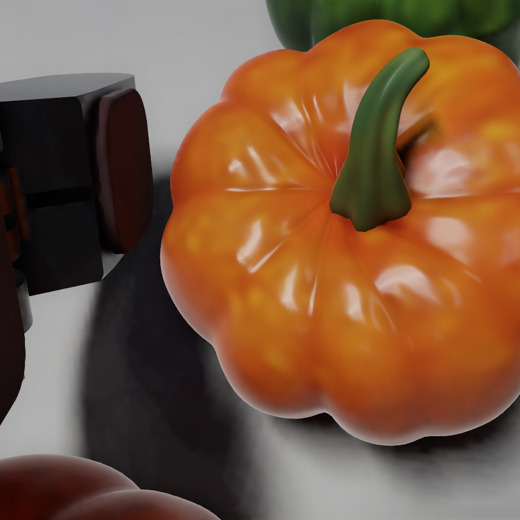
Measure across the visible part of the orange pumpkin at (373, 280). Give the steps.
Real size ≈ 7.0 cm
Opposite edges: (343, 429), (424, 37)
Size in pixels = √((424 − 343)² + (429 − 37)²) = 400 px
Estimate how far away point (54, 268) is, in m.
0.113
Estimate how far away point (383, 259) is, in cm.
10.1
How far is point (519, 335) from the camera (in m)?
0.103
